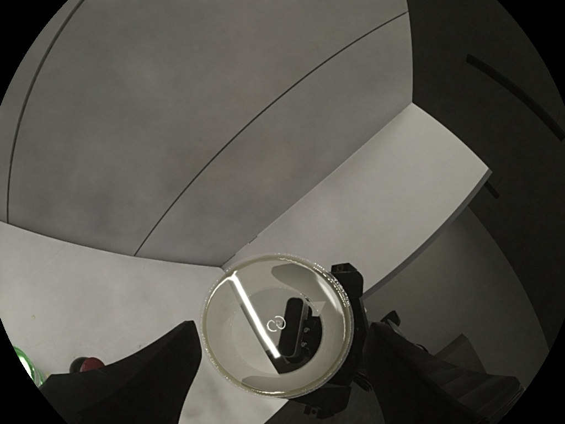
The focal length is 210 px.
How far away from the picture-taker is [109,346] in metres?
0.266

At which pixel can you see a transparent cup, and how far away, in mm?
(303, 329), 62 mm

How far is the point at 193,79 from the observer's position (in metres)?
0.277

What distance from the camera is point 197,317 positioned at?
549 millimetres

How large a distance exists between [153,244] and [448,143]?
3.375 feet

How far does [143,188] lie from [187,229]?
0.682ft

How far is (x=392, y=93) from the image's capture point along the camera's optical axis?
550 mm

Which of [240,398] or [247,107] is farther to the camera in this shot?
[240,398]

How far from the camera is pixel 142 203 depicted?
1.317ft

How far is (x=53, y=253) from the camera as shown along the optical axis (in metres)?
0.264

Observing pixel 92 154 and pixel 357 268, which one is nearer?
pixel 92 154

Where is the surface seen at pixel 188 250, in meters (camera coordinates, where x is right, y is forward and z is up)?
(-0.311, 0.636, -0.130)

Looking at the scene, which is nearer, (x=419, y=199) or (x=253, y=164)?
(x=253, y=164)

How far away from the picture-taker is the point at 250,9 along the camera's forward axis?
220 mm

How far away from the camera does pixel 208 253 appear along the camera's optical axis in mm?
713

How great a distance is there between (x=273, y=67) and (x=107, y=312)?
2.100 ft

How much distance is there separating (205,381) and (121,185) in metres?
0.518

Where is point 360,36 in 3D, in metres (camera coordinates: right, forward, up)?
(0.179, 0.334, 0.405)
